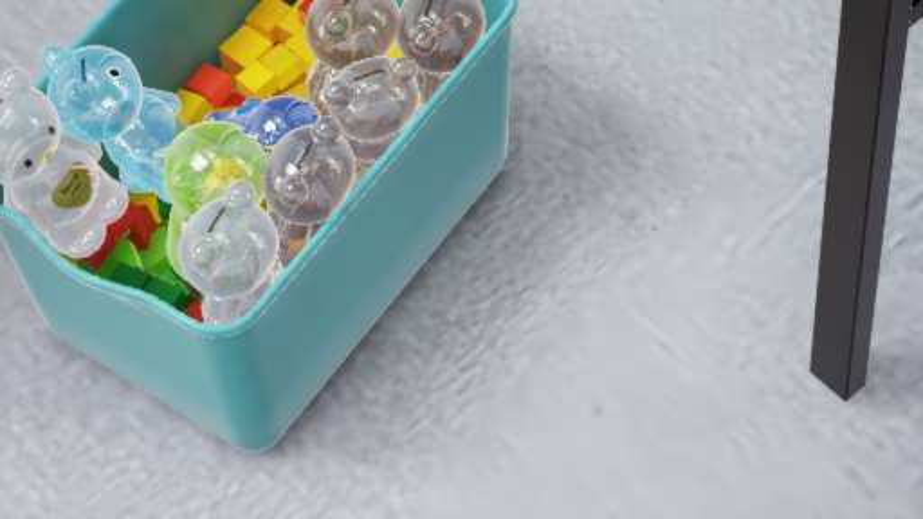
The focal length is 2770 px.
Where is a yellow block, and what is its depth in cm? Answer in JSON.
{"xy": [251, 47], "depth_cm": 242.4}
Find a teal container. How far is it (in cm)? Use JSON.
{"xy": [278, 339], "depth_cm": 218.1}
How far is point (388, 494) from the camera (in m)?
2.28
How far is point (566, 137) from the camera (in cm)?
245.8
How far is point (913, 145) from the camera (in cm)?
243.1
